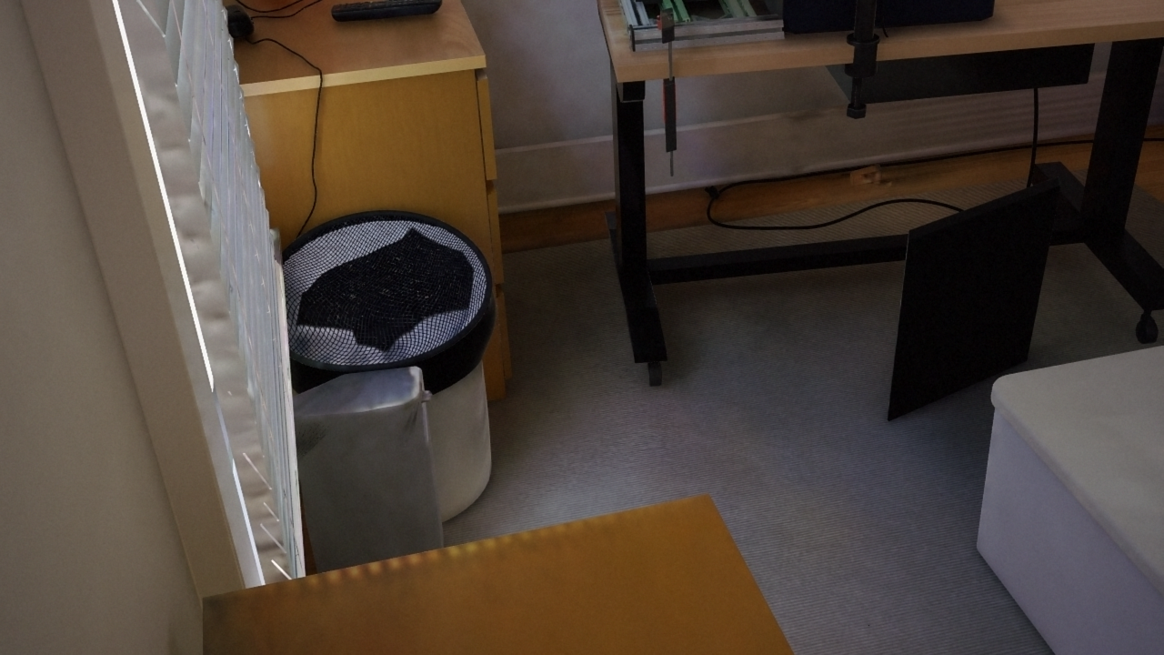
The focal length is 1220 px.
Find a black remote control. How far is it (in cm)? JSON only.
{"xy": [343, 12], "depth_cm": 233.4}
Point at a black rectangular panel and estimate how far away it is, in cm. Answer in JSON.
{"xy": [975, 266], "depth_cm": 236.6}
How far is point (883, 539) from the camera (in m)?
2.19
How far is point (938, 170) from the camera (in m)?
3.41
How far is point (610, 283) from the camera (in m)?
2.96
